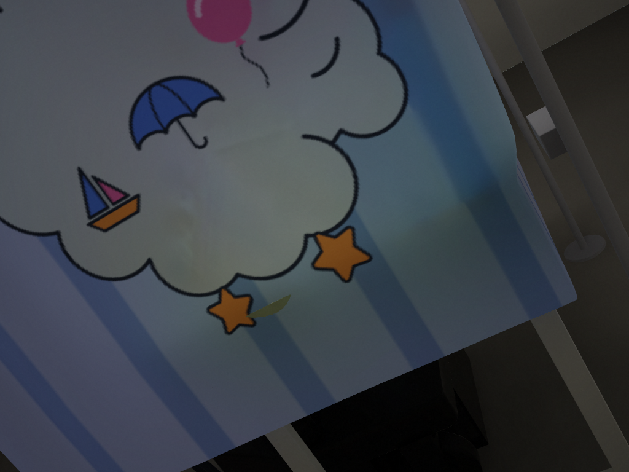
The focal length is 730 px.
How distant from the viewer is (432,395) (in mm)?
1432

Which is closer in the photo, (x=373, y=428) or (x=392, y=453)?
(x=373, y=428)

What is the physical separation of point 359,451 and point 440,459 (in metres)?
0.16

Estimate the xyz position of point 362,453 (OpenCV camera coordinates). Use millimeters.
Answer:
(98, 441, 1483)

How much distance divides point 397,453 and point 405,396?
227 millimetres

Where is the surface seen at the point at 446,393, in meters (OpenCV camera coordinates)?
(0.263, 0.312, 1.455)

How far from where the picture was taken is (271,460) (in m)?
1.56

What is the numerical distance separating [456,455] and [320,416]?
298 millimetres

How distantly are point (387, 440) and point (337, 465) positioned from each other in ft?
0.40

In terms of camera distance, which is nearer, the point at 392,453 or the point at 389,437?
the point at 389,437

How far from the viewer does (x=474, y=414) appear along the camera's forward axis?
1.62 meters

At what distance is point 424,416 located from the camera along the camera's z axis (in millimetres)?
1435

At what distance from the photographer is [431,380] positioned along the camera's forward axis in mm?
1476

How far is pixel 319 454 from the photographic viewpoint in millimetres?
1491

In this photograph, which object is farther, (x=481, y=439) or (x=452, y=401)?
(x=481, y=439)

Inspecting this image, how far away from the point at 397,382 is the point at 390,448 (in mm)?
137

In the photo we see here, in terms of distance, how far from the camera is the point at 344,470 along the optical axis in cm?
150.6

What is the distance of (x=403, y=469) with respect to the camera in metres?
1.51

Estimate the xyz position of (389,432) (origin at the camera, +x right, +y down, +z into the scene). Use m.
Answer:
(0.150, 0.392, 1.457)

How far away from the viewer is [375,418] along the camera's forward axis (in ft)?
4.83

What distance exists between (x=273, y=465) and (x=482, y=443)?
1.510 feet
